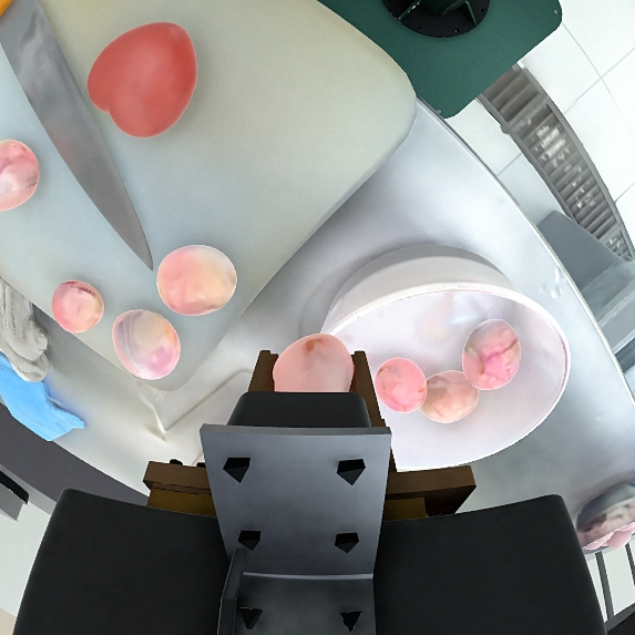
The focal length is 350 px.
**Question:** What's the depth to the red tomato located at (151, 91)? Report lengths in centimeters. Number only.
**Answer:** 11.7

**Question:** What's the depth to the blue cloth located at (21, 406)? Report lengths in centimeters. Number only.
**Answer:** 45.6

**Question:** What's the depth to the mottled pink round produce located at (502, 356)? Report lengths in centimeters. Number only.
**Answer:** 22.8

